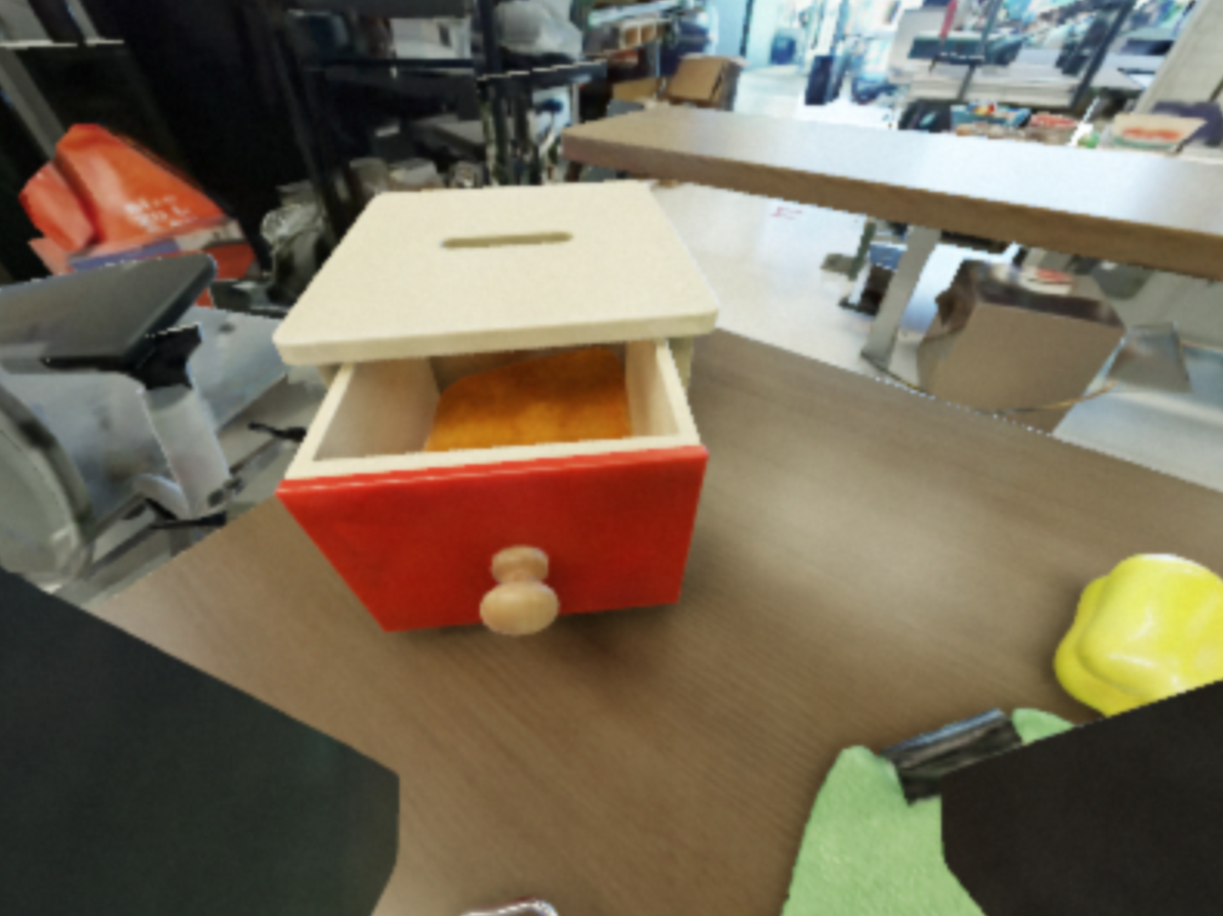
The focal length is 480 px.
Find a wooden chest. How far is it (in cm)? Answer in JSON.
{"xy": [419, 252], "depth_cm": 20.1}
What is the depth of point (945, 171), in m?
0.233
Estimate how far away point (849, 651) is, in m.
0.185
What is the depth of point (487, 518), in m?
0.139
